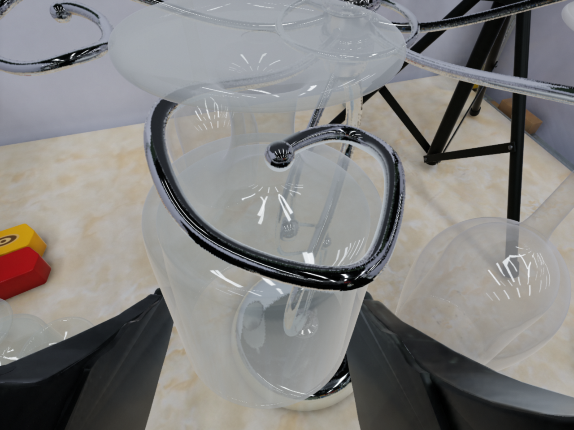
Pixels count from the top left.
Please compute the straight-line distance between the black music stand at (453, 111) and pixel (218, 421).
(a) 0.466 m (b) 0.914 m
(a) 0.466 m
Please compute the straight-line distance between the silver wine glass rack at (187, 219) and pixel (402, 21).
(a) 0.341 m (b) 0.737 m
(b) 0.737 m
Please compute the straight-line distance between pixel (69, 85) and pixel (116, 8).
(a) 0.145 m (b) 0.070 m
(a) 0.145 m
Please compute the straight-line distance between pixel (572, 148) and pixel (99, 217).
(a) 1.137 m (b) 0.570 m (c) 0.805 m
(c) 0.805 m
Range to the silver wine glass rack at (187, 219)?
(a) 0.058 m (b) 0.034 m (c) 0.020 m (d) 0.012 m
(a) 0.058 m
